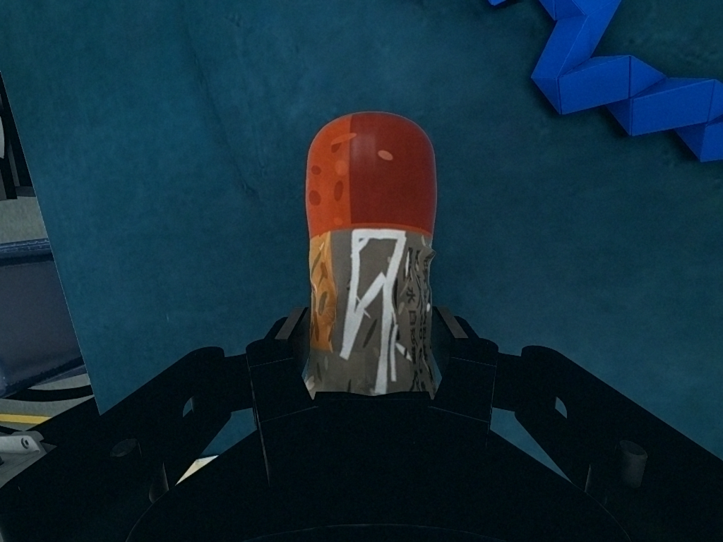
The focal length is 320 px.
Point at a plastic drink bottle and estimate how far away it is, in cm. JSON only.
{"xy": [361, 350], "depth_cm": 11.5}
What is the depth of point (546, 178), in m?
0.221
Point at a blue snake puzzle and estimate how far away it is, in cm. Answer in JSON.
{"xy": [696, 102], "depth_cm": 16.9}
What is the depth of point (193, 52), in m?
0.283
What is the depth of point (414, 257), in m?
0.128
